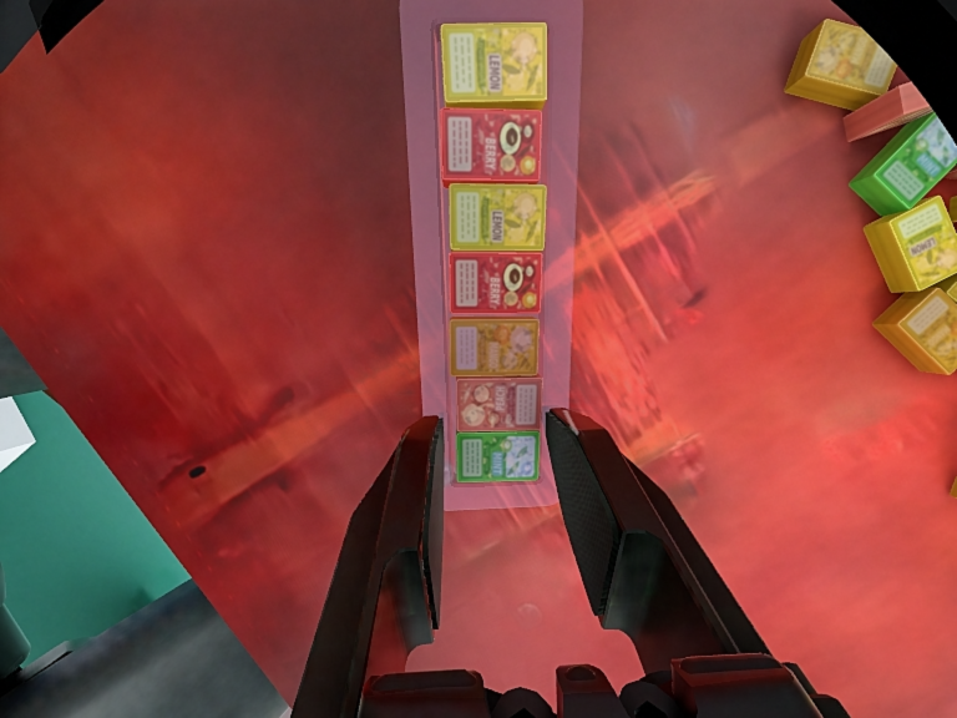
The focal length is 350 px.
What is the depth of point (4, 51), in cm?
1.0
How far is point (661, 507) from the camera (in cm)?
6.6
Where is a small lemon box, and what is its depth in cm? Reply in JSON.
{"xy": [915, 244], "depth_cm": 10.9}
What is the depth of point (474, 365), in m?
0.098
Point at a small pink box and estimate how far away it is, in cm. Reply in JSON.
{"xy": [896, 104], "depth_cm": 9.9}
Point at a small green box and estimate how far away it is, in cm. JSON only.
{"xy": [918, 173], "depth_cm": 10.6}
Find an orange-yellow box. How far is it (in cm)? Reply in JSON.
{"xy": [915, 325], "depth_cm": 11.2}
